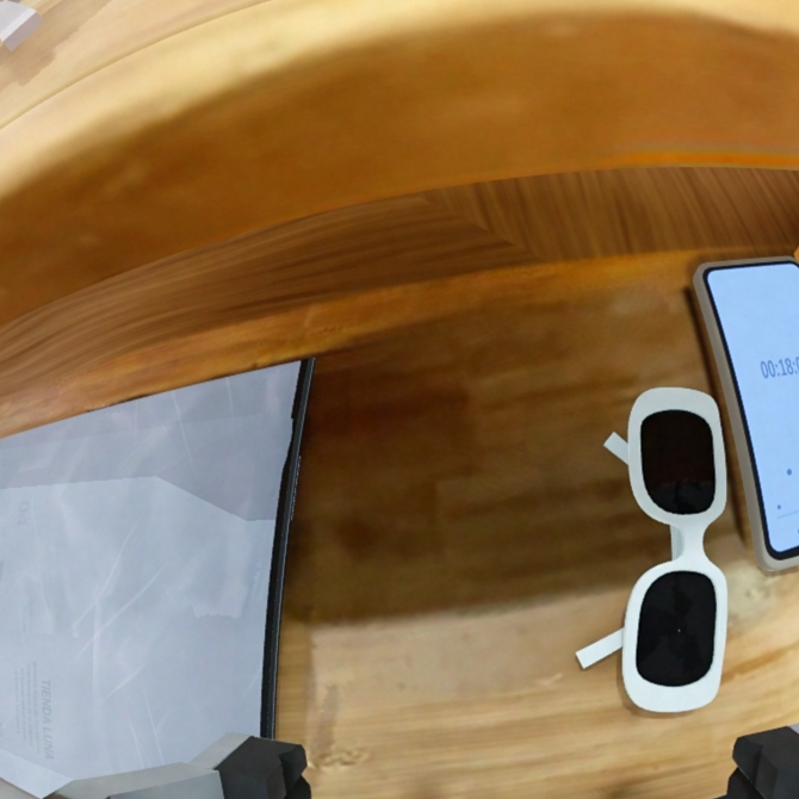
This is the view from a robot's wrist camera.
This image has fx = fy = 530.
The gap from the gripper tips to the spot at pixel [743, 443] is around 0.234 meters.
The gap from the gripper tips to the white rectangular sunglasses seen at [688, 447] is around 0.196 meters.
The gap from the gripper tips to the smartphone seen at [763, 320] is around 0.294 meters.
